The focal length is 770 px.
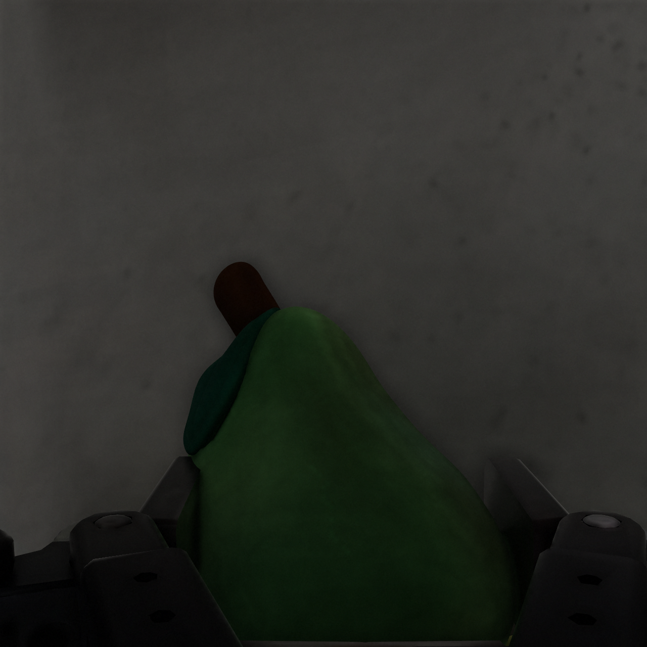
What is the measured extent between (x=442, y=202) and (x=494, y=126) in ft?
0.07

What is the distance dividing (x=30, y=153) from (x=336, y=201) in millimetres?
93

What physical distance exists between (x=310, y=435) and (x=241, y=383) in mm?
23

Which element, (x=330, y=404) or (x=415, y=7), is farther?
(x=415, y=7)

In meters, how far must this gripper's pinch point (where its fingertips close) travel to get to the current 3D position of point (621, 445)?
0.06

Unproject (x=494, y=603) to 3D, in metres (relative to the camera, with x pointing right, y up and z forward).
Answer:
(0.026, -0.043, 0.116)

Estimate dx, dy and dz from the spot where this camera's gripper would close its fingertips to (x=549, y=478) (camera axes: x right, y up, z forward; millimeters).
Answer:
(46, 1, 16)

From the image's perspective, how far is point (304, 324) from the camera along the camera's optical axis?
5.85 inches

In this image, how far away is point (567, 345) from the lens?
17.3 cm

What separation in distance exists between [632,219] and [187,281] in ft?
0.36

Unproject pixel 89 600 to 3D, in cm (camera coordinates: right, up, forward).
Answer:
(-2.4, -2.8, 7.7)

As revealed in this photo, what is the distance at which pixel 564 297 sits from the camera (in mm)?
174

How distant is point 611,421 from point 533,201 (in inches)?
2.08

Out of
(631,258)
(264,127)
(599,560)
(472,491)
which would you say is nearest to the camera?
(599,560)

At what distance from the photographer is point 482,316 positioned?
179 millimetres

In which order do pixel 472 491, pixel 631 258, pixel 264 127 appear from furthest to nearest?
1. pixel 264 127
2. pixel 631 258
3. pixel 472 491

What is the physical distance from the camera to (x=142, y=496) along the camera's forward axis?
0.655 feet

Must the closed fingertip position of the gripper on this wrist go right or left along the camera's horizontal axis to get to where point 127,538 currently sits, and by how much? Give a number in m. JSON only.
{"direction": "left", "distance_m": 0.031}

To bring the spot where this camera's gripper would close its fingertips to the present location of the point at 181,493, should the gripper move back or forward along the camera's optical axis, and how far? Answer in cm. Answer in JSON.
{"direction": "back", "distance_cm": 2.9}

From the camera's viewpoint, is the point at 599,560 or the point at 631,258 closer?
the point at 599,560

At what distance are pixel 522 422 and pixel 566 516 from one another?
0.216ft

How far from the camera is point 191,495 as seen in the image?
0.13 m

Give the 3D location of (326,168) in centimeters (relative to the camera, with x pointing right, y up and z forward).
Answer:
(0.1, 3.9, 19.3)

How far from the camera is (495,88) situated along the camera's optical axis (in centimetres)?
18.3

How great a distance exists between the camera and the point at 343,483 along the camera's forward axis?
124mm

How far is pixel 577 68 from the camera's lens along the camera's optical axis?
0.583 ft

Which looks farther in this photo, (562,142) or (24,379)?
(24,379)
